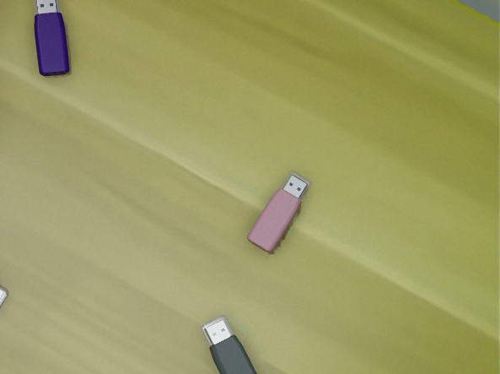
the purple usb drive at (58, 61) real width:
20 millimetres
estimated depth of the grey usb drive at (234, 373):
1119 millimetres
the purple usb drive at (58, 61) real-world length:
41 millimetres
